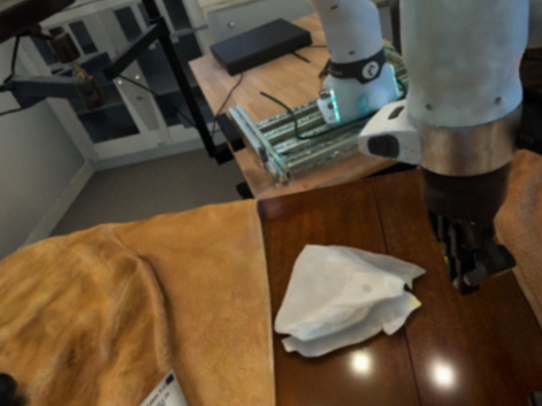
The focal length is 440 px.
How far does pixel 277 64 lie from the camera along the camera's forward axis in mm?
1521

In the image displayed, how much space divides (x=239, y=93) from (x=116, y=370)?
102.0 centimetres

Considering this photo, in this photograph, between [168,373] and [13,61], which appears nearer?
[168,373]

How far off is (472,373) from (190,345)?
33.9cm

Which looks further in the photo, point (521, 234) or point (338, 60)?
point (338, 60)

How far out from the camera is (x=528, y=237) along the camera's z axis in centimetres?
57.2

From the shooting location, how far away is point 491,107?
12.63 inches

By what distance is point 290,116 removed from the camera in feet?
3.591

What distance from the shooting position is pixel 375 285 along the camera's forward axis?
0.550 meters

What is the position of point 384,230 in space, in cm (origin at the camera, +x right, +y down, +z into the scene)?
(17.3, 4.2, 67.0)

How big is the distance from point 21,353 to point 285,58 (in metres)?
1.228

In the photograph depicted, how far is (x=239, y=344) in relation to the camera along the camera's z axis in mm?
572

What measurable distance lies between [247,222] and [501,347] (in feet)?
1.389

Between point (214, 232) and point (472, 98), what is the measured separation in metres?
0.528

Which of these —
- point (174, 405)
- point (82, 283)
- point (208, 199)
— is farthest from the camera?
point (208, 199)

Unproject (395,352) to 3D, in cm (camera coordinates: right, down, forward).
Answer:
(14.3, 17.2, 51.0)

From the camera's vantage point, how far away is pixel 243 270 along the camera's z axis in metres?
0.678

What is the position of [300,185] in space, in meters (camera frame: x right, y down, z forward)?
(0.062, -0.036, 0.909)

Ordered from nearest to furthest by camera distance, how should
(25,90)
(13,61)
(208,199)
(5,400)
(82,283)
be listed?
(5,400) → (13,61) → (25,90) → (82,283) → (208,199)

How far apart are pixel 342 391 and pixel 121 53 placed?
2.412 ft

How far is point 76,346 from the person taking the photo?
0.633m

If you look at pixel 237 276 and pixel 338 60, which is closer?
pixel 237 276

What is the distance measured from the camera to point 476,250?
438 millimetres
